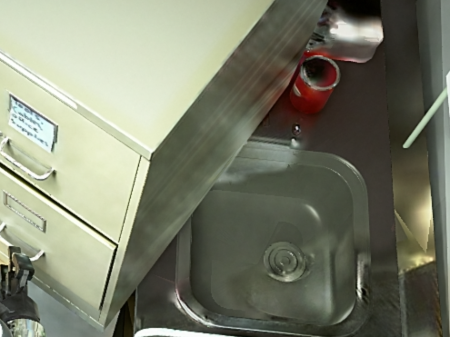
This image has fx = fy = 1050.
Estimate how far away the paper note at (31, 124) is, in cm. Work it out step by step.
Physical size: about 7.6 cm
Edge pixels: (10, 110), (52, 139)
Apparent size = sqrt((52 - 10)^2 + (139 - 110)^2) = 51 px
Distance = focal length * physical size / apparent size = 1050 * 7.6 / 51 = 156.5 cm
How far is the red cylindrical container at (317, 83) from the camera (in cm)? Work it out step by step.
Physical size: about 13.5 cm
Edge pixels: (300, 111), (328, 57)
Apparent size = sqrt((328 - 300)^2 + (111 - 57)^2) = 61 px
Distance = focal length * physical size / apparent size = 1050 * 13.5 / 61 = 232.4 cm
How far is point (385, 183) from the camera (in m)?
2.215
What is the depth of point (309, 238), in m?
2.319
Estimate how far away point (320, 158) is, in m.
2.239
